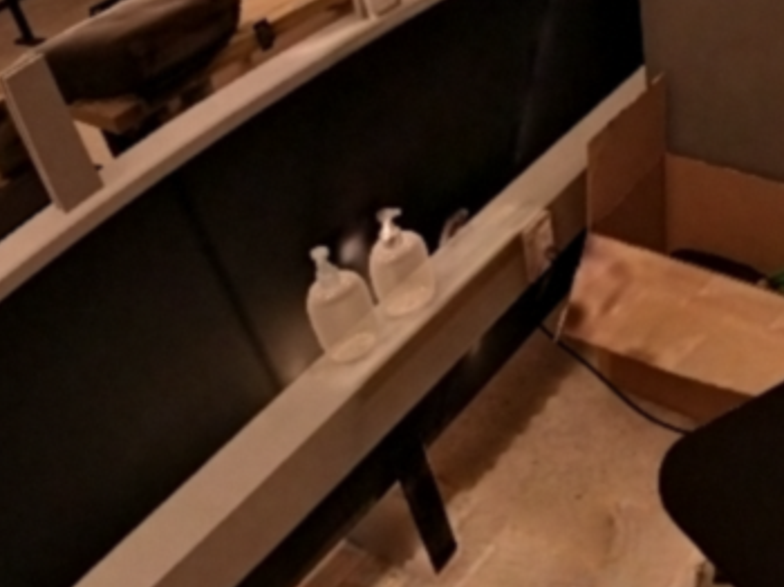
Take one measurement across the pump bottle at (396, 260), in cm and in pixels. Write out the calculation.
Actual size ≈ 8.4 cm
Endpoints: (369, 267), (427, 253)
Size in the image = √((427 - 369)² + (267 - 253)²) = 60 px
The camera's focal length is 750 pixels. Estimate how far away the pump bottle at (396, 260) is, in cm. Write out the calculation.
Distance from the camera = focal length × actual size / size in the image = 750 × 8.4 / 60 = 105.0 cm
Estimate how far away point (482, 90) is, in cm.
109.4
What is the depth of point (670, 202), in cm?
137.3
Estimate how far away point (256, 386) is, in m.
0.948
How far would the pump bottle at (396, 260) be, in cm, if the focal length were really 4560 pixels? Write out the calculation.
Distance from the camera = focal length × actual size / size in the image = 4560 × 8.4 / 60 = 638.4 cm
